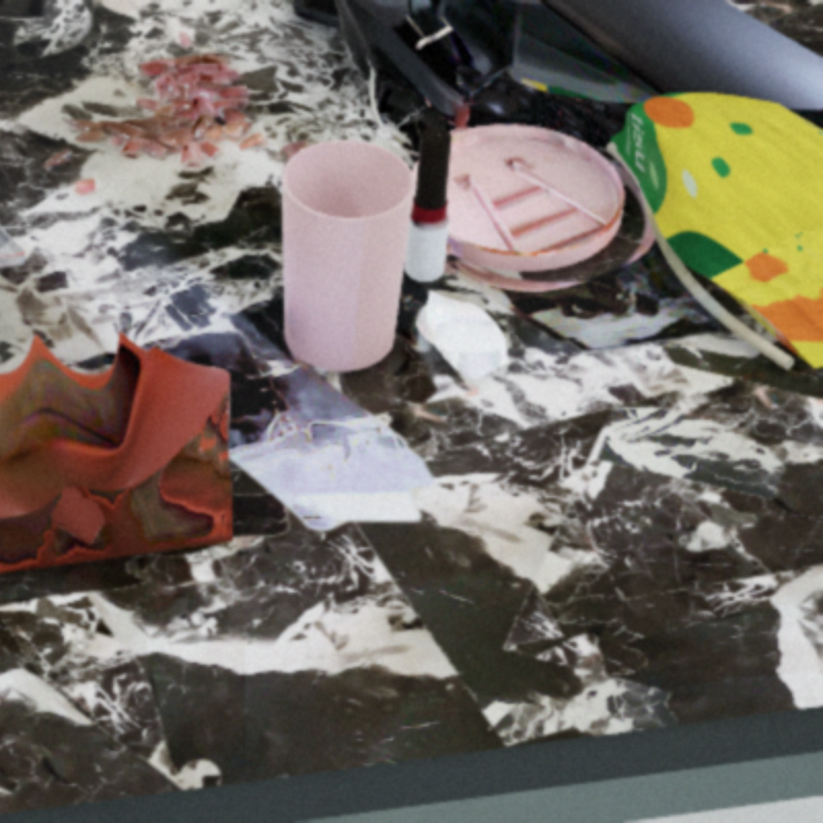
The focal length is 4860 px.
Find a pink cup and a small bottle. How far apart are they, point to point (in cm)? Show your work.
Pink cup: at (342, 284), depth ~ 295.7 cm
Small bottle: at (433, 190), depth ~ 303.6 cm
Difference in the image plane ~ 8.5 cm
Depth difference = 303.6 - 295.7 = 7.9 cm
Total distance = sqrt(difference in the image plane**2 + depth difference**2) = sqrt(8.5**2 + 7.9**2) = 11.6 cm
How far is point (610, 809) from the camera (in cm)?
275.5
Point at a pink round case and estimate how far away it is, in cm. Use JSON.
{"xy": [577, 196], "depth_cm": 314.3}
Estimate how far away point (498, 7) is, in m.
3.180
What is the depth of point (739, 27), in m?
3.183
